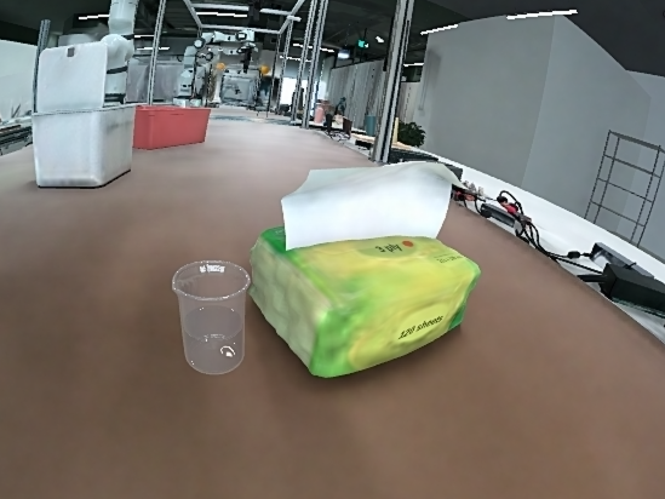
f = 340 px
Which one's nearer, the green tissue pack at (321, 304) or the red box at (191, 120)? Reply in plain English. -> the green tissue pack
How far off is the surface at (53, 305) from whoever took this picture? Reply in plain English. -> The surface at (53, 305) sits about 0.179 metres away.
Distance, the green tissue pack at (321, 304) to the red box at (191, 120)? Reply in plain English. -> Somewhere around 0.872 metres.
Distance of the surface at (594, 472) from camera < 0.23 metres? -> Yes
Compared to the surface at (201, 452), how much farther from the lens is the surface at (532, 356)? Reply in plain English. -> That's about 0.096 metres.
